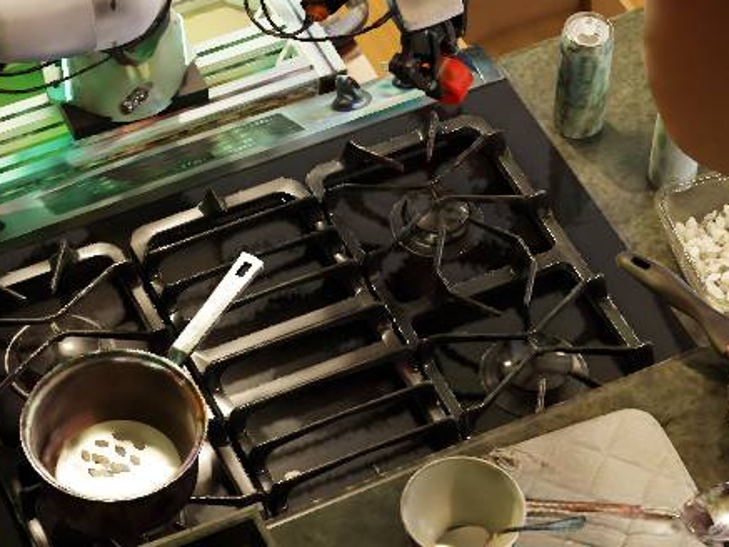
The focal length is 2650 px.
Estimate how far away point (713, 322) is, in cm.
255.5
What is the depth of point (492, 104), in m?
3.04
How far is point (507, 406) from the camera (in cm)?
275.0
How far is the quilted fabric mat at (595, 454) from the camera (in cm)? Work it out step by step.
Real size ~ 17.7 cm
Edges: (494, 447), (682, 461)
Apparent size = sqrt((682 - 494)**2 + (461 - 447)**2) = 189 px
Distance from the camera = focal length * real size / apparent size = 2650 * 17.7 / 189 = 248.2 cm
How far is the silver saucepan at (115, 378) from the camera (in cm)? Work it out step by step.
Real size ~ 15.2 cm
Edges: (63, 362), (206, 406)
Apparent size = sqrt((206 - 63)**2 + (406 - 362)**2) = 150 px
Distance from the camera = focal length * real size / apparent size = 2650 * 15.2 / 150 = 268.5 cm
